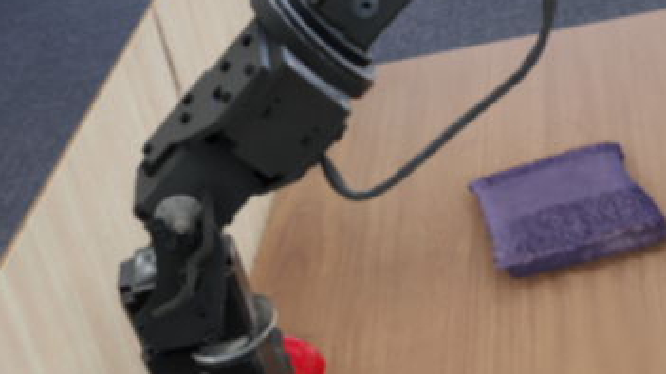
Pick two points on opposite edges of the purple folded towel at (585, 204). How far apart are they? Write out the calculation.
Real size ~ 9.4 cm
Edge pixels: (489, 234), (641, 187)
Size in pixels = sqrt((641 - 489)**2 + (234 - 187)**2) = 159 px
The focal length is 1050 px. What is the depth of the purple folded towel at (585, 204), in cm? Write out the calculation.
Depth = focal length * real size / size in pixels = 1050 * 9.4 / 159 = 62.1 cm
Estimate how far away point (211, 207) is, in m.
0.363
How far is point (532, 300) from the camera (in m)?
0.605
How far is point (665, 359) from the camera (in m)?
0.544
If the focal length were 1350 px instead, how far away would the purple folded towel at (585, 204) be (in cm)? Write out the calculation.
Depth = focal length * real size / size in pixels = 1350 * 9.4 / 159 = 79.8 cm
